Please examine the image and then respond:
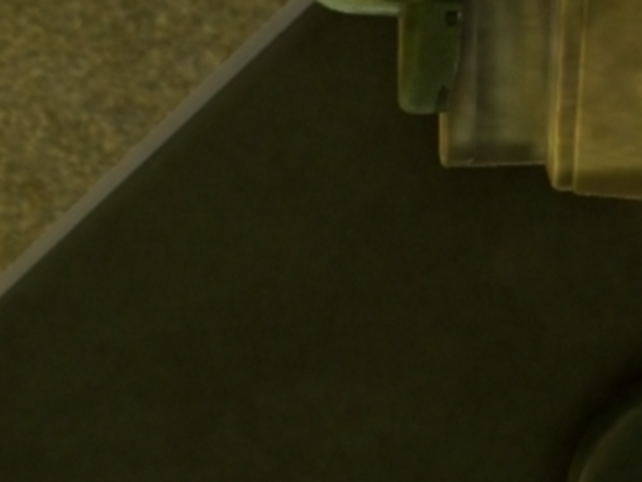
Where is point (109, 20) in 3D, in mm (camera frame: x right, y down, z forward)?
(-184, -193, 994)

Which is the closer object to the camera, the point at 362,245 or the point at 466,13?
the point at 466,13

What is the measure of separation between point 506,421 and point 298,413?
44 mm

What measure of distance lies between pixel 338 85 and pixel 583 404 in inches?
3.45

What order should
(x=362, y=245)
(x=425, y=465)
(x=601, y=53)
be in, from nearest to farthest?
(x=601, y=53), (x=362, y=245), (x=425, y=465)

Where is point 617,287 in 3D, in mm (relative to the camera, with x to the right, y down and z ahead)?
(58, 9, 220)

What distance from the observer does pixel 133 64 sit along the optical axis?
1.01 m

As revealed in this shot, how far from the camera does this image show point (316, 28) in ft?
0.64

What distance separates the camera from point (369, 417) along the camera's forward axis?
237mm

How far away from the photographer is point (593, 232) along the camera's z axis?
214mm

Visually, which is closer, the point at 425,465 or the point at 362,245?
the point at 362,245

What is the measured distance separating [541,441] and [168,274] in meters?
0.09

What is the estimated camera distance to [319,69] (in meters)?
0.20

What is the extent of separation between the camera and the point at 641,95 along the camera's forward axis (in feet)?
0.51

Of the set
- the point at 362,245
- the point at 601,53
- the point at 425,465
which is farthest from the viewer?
the point at 425,465

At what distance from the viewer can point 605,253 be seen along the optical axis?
0.22m

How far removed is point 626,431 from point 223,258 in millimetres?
87

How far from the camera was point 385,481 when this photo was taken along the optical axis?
0.807ft

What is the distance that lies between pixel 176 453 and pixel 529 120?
0.11 metres

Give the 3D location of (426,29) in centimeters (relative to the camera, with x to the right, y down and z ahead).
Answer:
(1.2, -2.5, 13.1)

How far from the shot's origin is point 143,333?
22.7 centimetres
